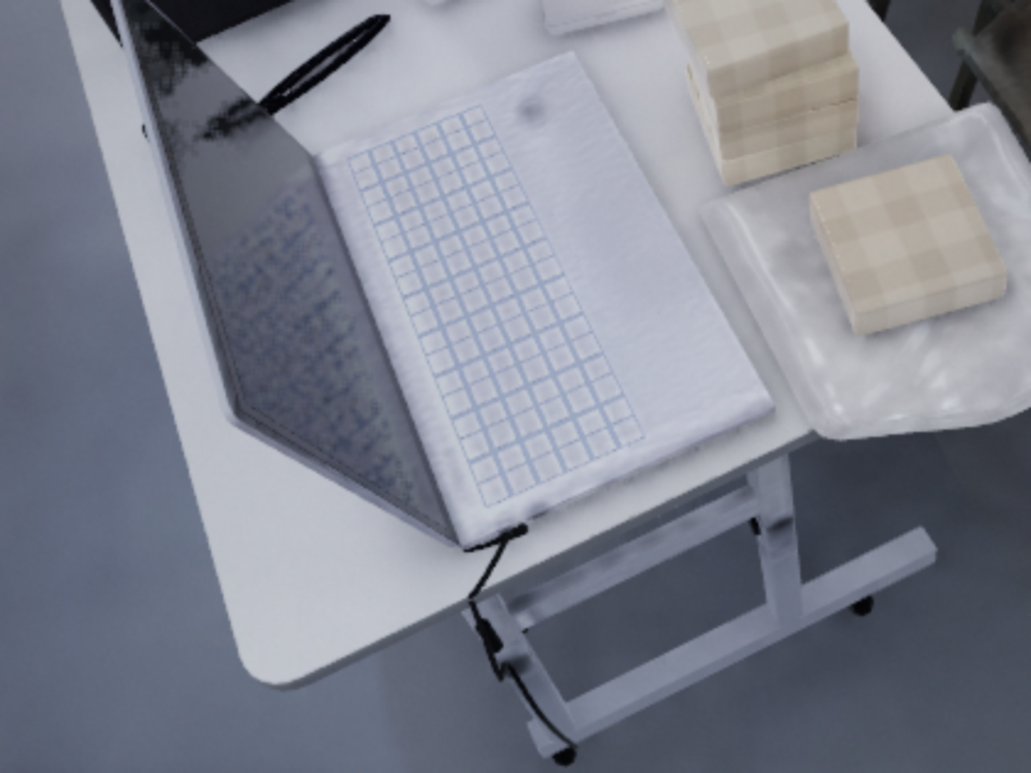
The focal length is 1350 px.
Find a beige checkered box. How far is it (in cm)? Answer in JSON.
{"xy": [872, 224], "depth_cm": 87.0}
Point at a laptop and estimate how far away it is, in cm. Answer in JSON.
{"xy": [590, 339], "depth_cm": 90.1}
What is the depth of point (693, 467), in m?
0.857
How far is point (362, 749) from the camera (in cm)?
148.6
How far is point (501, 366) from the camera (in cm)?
89.9
